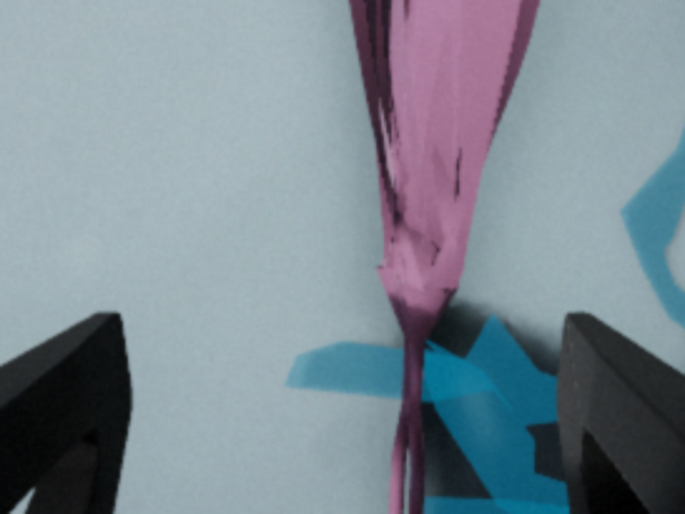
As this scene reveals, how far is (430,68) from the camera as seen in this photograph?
0.163 m

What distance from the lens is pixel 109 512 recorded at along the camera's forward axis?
11.8 centimetres

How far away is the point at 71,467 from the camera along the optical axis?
113mm

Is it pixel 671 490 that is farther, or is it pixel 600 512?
pixel 600 512

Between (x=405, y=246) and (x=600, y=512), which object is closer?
(x=600, y=512)

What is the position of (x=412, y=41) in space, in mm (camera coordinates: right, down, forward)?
(12, -36, 163)

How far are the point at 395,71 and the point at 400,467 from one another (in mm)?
77

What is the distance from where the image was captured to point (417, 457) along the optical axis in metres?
0.189

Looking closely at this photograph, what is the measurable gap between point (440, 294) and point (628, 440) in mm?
85

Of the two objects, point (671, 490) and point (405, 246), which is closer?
point (671, 490)

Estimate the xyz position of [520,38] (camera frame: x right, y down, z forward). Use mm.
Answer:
(30, -37, 167)

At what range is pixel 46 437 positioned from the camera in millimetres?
97

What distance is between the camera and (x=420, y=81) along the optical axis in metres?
0.166

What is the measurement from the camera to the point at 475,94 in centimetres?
16.2

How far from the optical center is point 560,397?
0.123m

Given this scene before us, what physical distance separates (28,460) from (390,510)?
0.117 m
